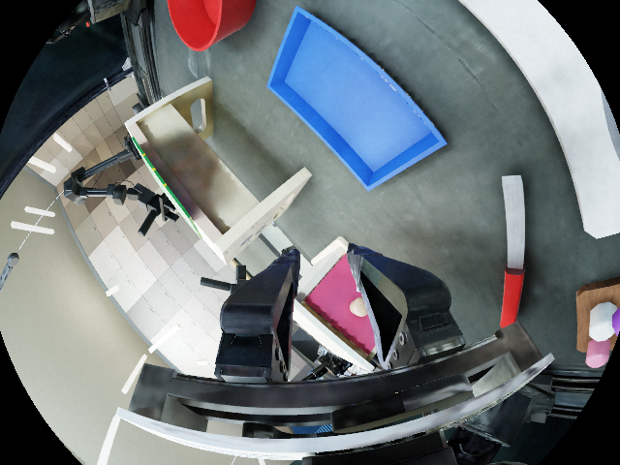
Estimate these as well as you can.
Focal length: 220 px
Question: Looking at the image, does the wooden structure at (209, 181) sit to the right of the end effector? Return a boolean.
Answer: False

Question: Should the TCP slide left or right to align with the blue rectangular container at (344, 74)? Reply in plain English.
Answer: right

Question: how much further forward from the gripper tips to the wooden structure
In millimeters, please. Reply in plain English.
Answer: Looks like 91 mm.

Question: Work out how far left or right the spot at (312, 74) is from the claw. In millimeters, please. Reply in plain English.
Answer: Just about 3 mm to the left.

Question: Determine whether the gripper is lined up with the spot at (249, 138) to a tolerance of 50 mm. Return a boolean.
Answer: False

